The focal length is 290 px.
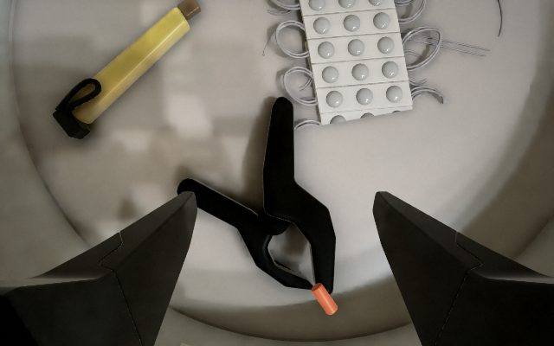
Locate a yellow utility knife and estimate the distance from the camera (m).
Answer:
[78,106], 0.226 m

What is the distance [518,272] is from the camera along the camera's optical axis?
0.07 m

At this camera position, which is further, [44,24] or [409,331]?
[44,24]

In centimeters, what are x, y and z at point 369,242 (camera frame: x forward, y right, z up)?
(23.4, 7.5, -5.7)

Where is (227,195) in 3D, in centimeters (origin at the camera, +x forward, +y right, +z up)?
(23.5, -4.1, -1.9)

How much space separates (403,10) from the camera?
247 mm

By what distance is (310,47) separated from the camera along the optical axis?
236mm

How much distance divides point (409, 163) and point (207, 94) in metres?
0.18

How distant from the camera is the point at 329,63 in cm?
23.6

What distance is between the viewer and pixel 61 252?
0.666ft

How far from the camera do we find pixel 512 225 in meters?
0.24

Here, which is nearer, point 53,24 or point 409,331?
point 409,331

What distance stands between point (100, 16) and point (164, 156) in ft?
0.44

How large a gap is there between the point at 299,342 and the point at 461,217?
0.545ft

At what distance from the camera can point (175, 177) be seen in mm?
236

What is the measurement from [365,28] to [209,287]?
247mm

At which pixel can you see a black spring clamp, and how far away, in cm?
(280, 143), 21.3 cm

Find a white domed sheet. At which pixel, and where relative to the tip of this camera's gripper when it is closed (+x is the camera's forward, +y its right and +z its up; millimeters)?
[342, 79], offset (117, 50, 90)

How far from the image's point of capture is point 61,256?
19.9 cm
